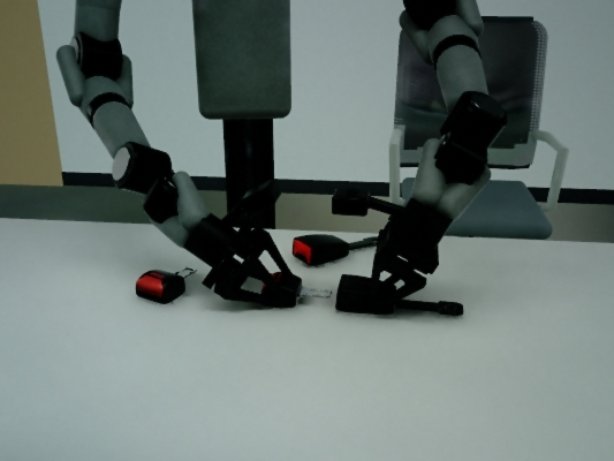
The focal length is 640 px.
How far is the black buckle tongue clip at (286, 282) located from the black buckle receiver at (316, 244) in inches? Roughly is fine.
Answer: 5 in
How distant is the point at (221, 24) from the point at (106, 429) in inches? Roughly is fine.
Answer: 29 in
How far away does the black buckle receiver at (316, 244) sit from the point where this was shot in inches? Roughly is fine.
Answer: 36 in
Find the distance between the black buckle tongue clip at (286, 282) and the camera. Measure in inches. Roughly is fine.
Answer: 32 in
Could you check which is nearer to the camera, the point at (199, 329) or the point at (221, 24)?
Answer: the point at (199, 329)
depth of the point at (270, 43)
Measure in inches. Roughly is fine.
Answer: 44 in
